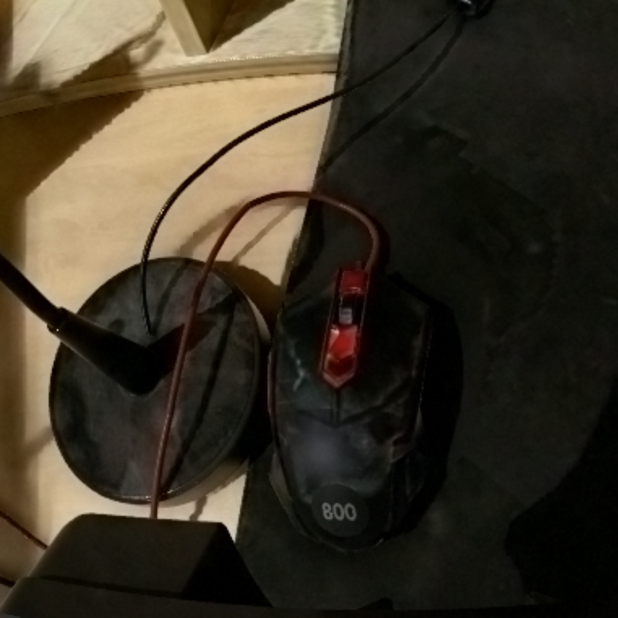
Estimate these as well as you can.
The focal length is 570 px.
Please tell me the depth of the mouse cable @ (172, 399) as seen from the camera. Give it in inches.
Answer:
8.9 inches
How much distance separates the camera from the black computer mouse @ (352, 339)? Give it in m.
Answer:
0.219 meters
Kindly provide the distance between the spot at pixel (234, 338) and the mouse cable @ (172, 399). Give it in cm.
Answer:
4.0 centimeters
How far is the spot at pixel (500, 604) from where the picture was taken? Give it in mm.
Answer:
194 millimeters
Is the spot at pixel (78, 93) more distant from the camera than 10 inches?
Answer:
yes
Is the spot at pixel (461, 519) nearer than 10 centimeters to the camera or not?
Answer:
no
